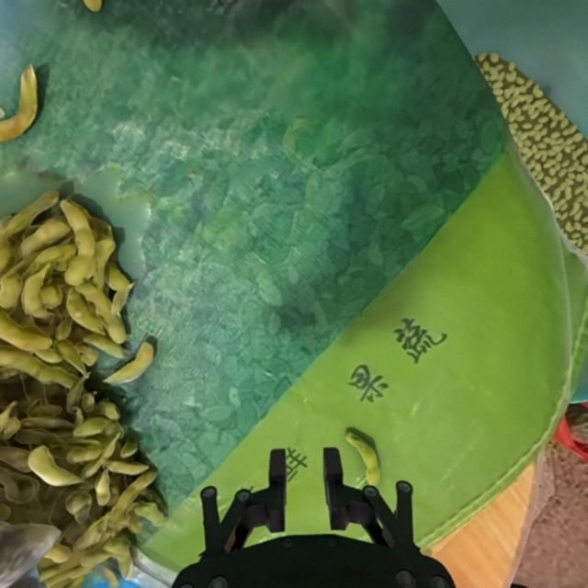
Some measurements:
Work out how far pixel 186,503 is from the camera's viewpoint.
Around 10.9 in.
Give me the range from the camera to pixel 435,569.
Its depth is about 4.3 in.
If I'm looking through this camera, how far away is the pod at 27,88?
That's 7.7 in.
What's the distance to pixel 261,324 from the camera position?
The depth is 9.4 in.
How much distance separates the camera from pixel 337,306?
Around 9.3 in.
